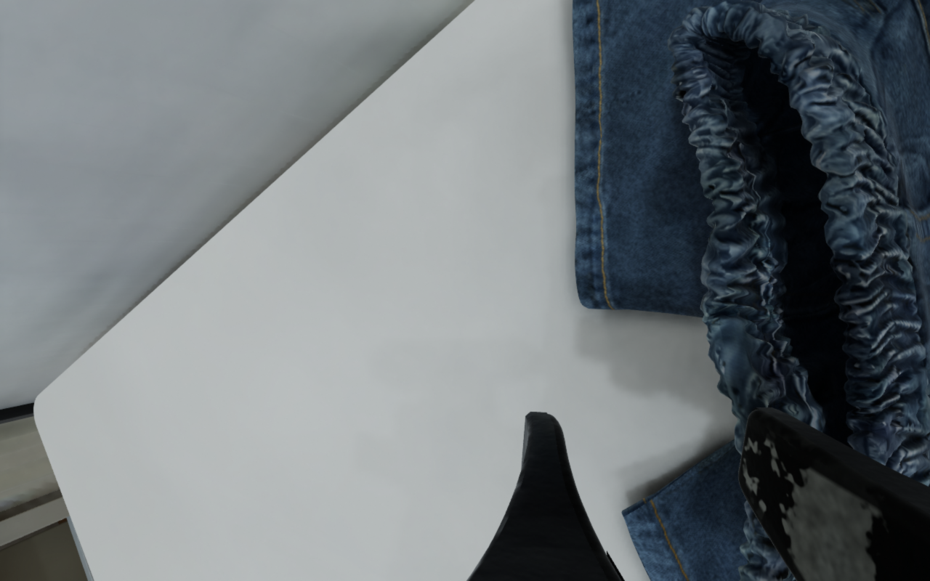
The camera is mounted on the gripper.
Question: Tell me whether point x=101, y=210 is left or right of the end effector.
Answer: left

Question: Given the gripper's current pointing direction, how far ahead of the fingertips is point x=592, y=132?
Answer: 15.7 cm

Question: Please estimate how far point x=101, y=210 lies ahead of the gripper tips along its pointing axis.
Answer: 25.9 cm

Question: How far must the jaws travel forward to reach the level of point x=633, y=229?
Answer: 13.6 cm

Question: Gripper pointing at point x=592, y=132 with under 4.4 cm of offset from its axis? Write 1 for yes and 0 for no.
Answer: 0

